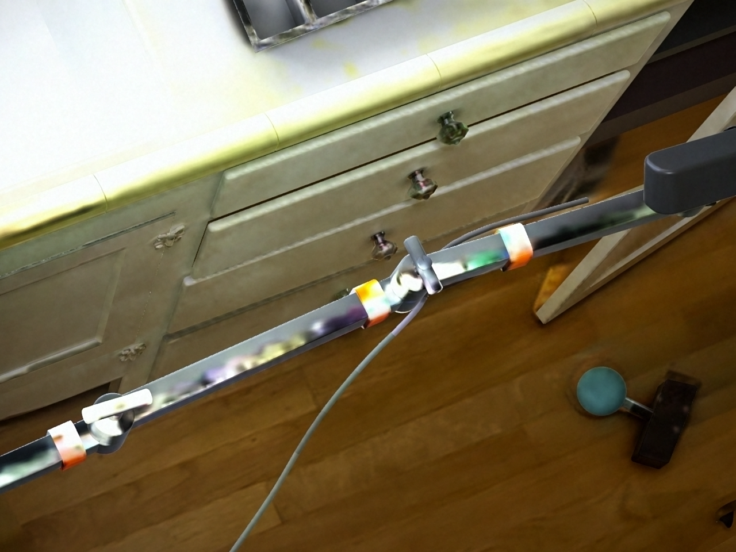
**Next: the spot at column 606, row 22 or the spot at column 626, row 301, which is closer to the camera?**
The spot at column 606, row 22

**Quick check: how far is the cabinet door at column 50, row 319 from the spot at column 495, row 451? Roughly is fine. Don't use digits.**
Seventy-five centimetres

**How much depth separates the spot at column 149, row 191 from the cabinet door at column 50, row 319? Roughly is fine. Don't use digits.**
Thirty-five centimetres

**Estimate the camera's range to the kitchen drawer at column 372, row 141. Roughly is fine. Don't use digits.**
Two hundred centimetres

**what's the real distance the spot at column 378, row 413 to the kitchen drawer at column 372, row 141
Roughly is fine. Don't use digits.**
Seventy-five centimetres

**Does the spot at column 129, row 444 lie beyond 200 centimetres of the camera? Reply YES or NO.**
YES

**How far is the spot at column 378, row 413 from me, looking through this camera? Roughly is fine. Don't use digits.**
Two hundred sixty-nine centimetres

